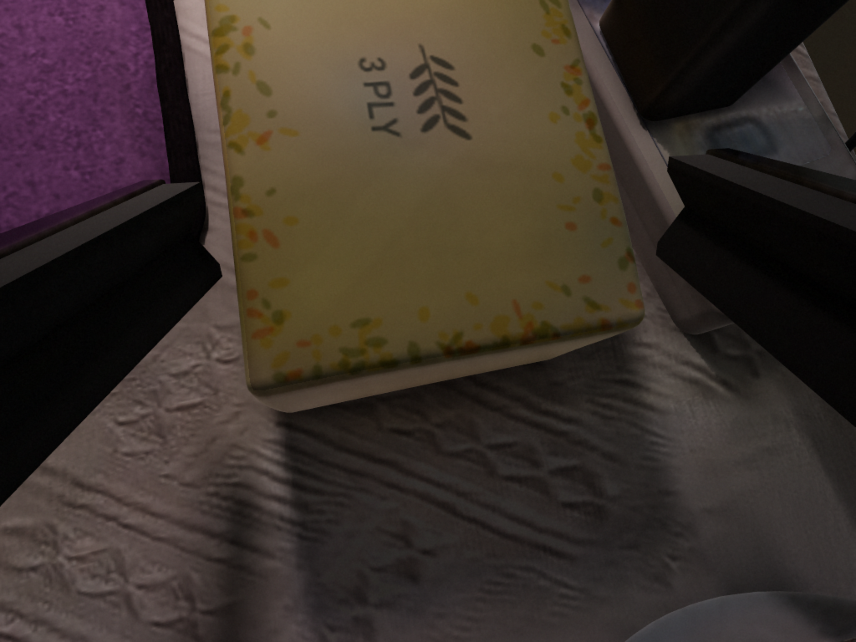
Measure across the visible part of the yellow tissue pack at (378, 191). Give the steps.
Real size ≈ 8.4 cm
Edges: (228, 208), (612, 167)
Size in pixels = √((612 - 228)² + (208 - 167)²) = 386 px
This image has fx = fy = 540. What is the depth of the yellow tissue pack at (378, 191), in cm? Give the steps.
Depth = focal length × real size / size in pixels = 540 × 8.4 / 386 = 11.8 cm
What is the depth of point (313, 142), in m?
0.114
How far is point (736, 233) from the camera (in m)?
0.090
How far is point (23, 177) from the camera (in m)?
0.149
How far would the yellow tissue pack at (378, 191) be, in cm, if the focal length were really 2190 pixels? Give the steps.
Depth = focal length × real size / size in pixels = 2190 × 8.4 / 386 = 47.7 cm
